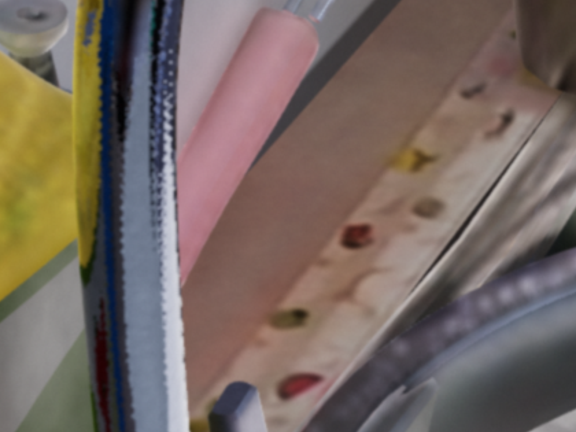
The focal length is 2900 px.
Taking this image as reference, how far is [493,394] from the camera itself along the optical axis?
2.595 ft

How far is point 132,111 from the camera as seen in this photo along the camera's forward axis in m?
0.49

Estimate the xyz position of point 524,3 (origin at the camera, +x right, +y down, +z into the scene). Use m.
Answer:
(0.071, -0.064, 0.868)

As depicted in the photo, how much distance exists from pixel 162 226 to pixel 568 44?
0.38m

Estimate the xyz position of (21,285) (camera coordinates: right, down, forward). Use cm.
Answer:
(-4.9, 1.3, 53.0)

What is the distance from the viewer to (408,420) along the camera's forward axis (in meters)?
0.76

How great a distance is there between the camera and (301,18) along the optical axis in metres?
0.81

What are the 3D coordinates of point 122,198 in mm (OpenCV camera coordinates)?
(-28, -3, 498)

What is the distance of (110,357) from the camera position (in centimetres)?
52.0

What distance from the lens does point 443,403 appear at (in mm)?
776

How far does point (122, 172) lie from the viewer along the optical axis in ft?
1.62

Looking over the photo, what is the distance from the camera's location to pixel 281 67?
2.633 feet

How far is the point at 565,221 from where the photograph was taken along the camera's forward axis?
834mm
